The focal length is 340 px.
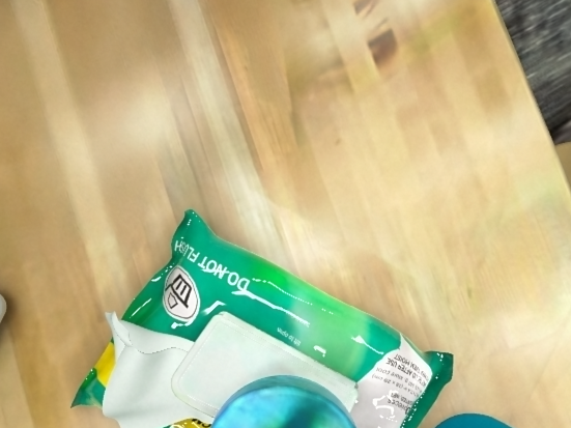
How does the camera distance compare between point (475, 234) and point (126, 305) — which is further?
point (475, 234)

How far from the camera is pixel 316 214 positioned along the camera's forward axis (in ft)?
0.974

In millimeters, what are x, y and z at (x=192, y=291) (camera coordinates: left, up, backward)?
(65, -58, -230)

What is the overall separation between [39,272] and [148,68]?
201 mm

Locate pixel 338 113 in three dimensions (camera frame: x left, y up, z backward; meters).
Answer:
(-0.048, 0.084, -0.321)

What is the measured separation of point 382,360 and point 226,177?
0.642 feet

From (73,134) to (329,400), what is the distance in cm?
30.9

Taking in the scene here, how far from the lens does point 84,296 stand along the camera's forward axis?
0.900 ft

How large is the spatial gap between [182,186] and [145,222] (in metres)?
0.045

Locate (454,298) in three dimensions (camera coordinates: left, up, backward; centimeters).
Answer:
(-14.6, -7.7, -28.0)

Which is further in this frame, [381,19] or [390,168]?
[381,19]

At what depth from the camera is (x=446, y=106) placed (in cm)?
32.6

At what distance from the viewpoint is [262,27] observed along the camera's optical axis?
0.341 m

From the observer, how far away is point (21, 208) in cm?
29.3

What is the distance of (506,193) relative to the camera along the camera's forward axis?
12.03 inches

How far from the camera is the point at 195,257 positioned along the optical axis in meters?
0.240

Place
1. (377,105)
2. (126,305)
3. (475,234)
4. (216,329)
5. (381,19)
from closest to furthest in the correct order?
(216,329), (126,305), (475,234), (377,105), (381,19)

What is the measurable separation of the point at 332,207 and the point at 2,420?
0.322 metres

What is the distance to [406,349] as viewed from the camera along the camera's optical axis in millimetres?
224

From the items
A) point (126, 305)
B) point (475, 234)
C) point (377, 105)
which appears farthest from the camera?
point (377, 105)

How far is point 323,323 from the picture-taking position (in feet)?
0.727

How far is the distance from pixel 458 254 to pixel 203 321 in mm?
222

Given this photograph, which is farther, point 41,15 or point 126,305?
point 41,15
